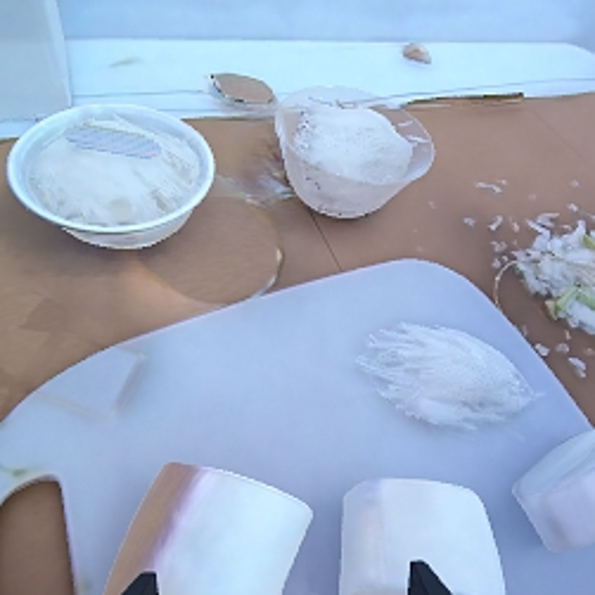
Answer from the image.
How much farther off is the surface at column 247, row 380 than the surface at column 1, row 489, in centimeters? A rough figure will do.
5

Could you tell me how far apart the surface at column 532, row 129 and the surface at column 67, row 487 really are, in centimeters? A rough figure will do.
52

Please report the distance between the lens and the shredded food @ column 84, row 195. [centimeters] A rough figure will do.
24

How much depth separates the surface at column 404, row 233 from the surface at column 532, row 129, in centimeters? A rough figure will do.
13

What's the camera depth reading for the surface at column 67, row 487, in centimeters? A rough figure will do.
20

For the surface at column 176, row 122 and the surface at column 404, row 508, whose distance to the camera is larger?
surface at column 176, row 122

